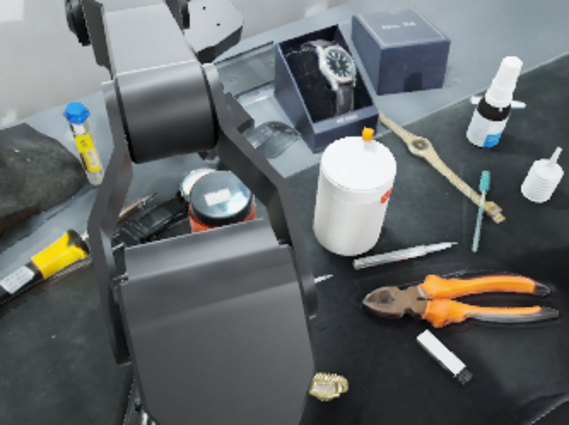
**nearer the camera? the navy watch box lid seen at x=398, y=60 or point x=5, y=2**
point x=5, y=2

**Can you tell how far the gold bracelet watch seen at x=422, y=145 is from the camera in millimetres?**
656

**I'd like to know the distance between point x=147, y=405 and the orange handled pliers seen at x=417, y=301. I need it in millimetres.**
356

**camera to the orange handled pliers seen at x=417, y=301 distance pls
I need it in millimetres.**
531

